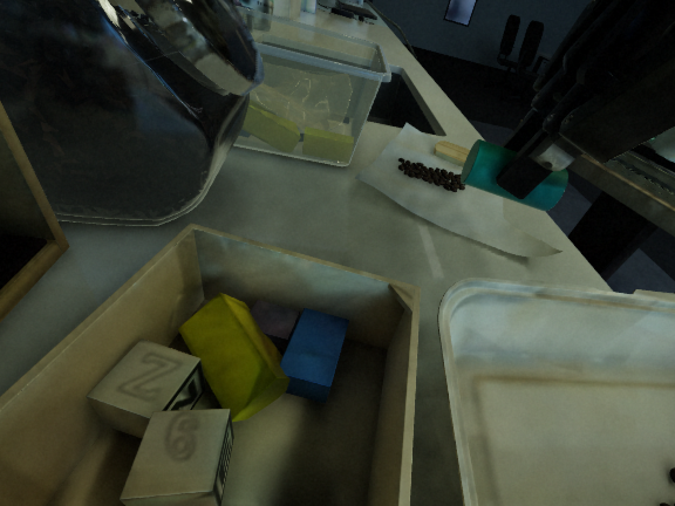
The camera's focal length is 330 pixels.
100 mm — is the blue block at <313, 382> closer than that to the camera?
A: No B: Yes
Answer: A
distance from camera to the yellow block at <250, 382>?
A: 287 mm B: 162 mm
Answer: B
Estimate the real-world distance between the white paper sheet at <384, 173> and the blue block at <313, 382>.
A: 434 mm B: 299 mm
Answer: B
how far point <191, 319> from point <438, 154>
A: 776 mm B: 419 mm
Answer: B
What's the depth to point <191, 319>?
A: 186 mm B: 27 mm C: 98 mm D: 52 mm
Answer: A
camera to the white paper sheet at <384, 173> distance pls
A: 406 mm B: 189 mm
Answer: A
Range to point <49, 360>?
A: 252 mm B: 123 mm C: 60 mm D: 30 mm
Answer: B
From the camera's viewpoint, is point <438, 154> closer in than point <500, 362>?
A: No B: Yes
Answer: A
